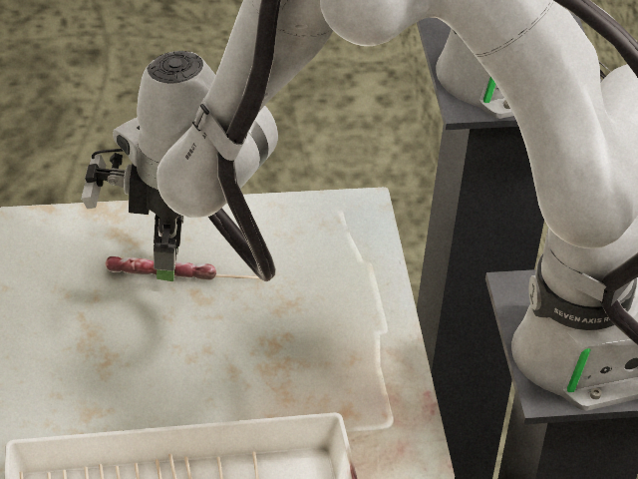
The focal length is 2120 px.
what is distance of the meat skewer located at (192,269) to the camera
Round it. 9 ft
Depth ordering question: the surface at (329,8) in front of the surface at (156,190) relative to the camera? Yes
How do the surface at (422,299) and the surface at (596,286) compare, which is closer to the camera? The surface at (596,286)
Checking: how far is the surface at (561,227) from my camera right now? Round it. 8 ft
